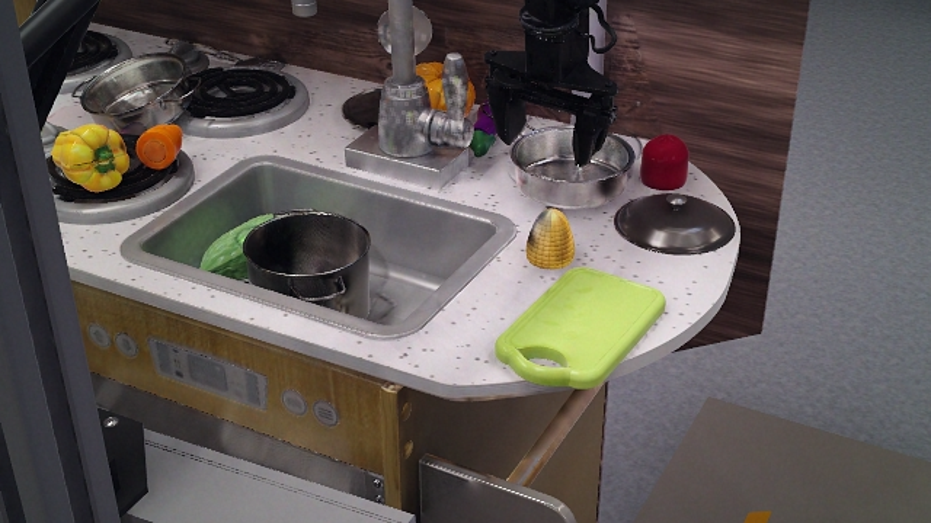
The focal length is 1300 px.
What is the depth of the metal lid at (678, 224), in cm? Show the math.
True size ≈ 9.3 cm
Edges: (613, 224), (734, 224)
Size in the image = 734 - 613 = 121 px
Distance from the camera = focal length × true size / size in the image = 1300 × 9.3 / 121 = 99.9 cm
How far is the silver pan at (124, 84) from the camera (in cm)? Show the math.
True size ≈ 9.1 cm
Edges: (91, 119), (186, 71)
Size in the image = √((186 - 91)² + (119 - 71)²) = 106 px
Distance from the camera = focal length × true size / size in the image = 1300 × 9.1 / 106 = 111.6 cm
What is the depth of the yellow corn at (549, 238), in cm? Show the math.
True size ≈ 4.5 cm
Edges: (549, 209), (549, 269)
Size in the image = 269 - 209 = 60 px
Distance from the camera = focal length × true size / size in the image = 1300 × 4.5 / 60 = 97.5 cm
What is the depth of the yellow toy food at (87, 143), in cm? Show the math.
True size ≈ 2.8 cm
Edges: (84, 125), (90, 161)
Size in the image = √((90 - 84)² + (161 - 125)²) = 36 px
Distance from the camera = focal length × true size / size in the image = 1300 × 2.8 / 36 = 101.1 cm
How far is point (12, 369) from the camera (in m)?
0.391
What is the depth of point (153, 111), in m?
1.114
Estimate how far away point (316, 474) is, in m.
0.944
